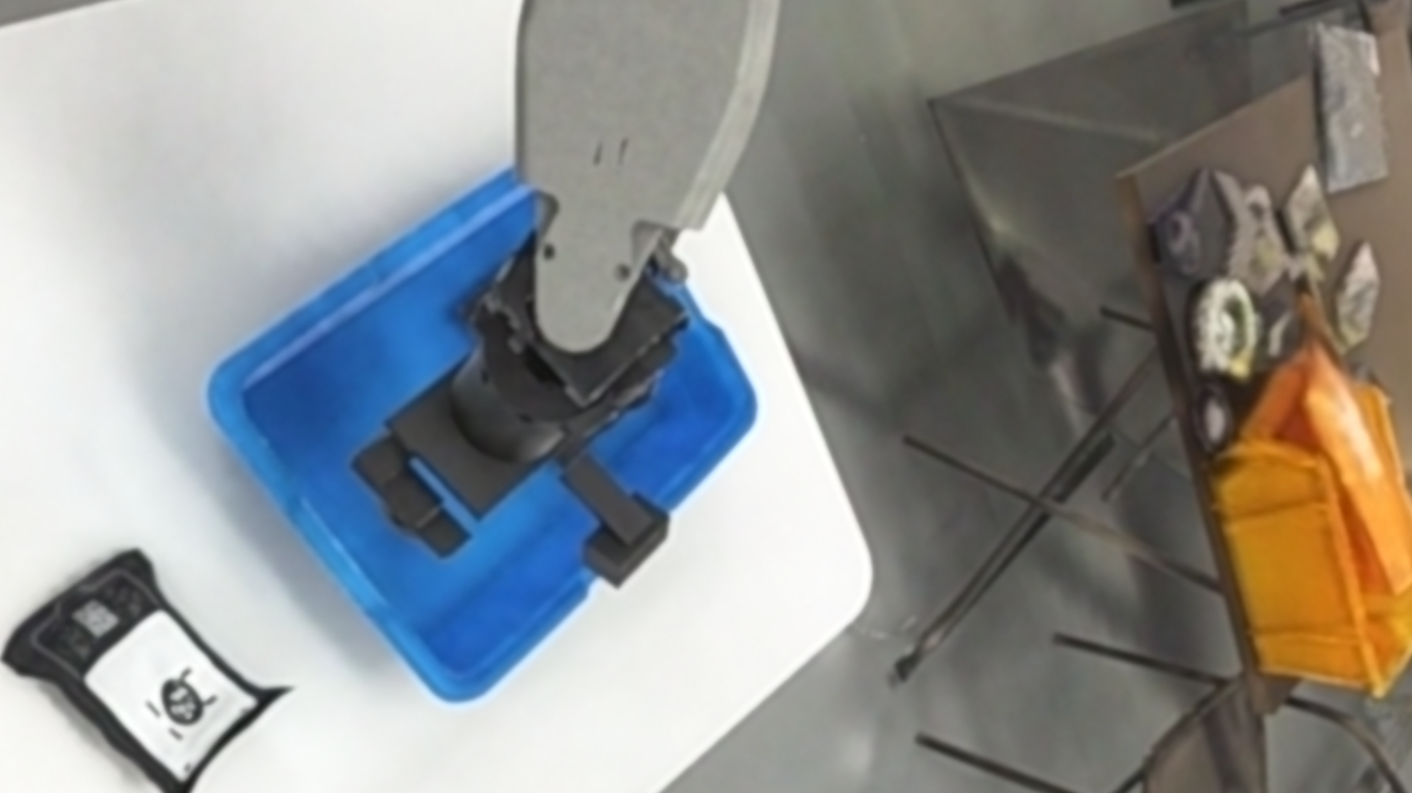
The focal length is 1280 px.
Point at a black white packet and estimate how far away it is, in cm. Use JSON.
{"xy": [138, 711], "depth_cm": 67.0}
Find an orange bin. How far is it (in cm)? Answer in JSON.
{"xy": [1303, 497], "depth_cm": 147.8}
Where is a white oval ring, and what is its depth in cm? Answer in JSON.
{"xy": [1204, 323], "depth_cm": 150.9}
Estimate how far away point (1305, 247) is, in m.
1.743
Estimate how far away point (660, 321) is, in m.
0.524
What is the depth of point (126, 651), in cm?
66.9
